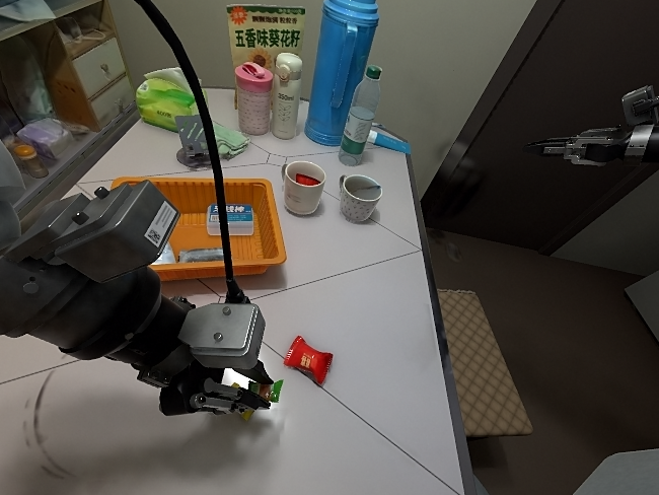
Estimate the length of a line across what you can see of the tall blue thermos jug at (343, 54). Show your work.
Physical size ≈ 11.5 cm
Endpoints: (317, 47), (366, 61)
Apparent size = √((366 − 317)² + (61 − 47)²) = 51 px
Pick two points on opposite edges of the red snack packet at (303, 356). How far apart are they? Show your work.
Physical size ≈ 6.4 cm
Endpoints: (289, 348), (328, 370)
Apparent size = √((328 − 289)² + (370 − 348)²) = 45 px
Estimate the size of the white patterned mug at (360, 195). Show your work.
Physical size ≈ 9.8 cm
Endpoints: (360, 175), (360, 221)
Apparent size = 221 − 175 = 46 px
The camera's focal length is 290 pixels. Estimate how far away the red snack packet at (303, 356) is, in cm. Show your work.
Distance = focal length × physical size / apparent size = 290 × 6.4 / 45 = 41.2 cm
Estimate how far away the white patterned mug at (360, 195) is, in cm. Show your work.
Distance = focal length × physical size / apparent size = 290 × 9.8 / 46 = 61.8 cm
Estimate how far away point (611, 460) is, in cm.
28.5
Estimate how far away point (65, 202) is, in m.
0.146
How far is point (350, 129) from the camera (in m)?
0.678
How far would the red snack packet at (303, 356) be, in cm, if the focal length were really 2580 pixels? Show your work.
Distance = focal length × physical size / apparent size = 2580 × 6.4 / 45 = 366.9 cm
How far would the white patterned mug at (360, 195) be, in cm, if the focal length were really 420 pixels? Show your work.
Distance = focal length × physical size / apparent size = 420 × 9.8 / 46 = 89.5 cm
